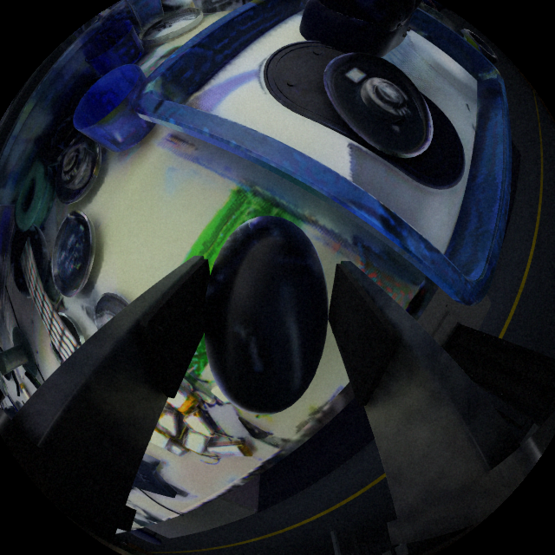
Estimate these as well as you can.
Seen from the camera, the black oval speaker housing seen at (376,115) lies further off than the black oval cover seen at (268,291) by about 4.5 cm.
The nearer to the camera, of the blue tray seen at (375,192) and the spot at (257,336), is the spot at (257,336).
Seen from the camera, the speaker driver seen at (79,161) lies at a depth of 11.8 cm.
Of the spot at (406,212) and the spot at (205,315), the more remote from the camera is the spot at (406,212).
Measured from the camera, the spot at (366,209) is 9.1 cm away.
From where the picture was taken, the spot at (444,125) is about 11.8 cm away.
